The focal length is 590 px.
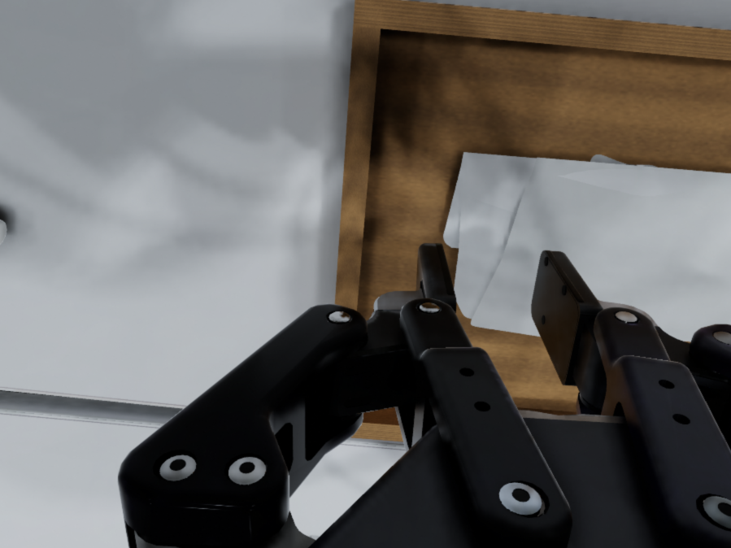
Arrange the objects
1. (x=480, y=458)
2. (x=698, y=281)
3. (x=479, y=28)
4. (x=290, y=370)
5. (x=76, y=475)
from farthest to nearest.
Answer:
(x=76, y=475)
(x=698, y=281)
(x=479, y=28)
(x=290, y=370)
(x=480, y=458)

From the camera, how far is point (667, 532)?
0.245 feet

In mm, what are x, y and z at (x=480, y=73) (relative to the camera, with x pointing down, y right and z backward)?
(-65, 37, -188)

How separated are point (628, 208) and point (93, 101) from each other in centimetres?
18.9

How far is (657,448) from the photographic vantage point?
0.274 feet

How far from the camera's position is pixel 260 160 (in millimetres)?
211

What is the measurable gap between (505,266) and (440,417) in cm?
12.4

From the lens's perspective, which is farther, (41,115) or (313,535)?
(313,535)

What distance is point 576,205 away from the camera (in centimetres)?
19.9

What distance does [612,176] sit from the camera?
0.196 m

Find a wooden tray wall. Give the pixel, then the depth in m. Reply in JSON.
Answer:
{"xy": [365, 69], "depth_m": 0.173}

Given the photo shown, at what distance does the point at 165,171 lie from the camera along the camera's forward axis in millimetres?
214

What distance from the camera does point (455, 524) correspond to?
78mm

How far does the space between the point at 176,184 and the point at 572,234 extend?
14.4 centimetres

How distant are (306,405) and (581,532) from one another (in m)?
0.067

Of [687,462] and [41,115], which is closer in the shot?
[687,462]

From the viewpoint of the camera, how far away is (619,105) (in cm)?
19.2

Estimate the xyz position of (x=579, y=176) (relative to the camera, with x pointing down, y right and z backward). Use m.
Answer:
(-0.033, 0.072, -0.196)
